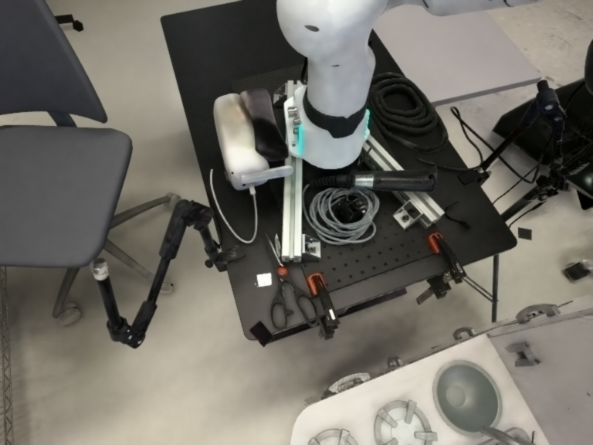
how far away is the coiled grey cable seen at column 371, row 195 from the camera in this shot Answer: 27.8 inches
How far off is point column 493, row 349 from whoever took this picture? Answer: 33.7 inches
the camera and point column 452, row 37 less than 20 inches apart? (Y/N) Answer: N
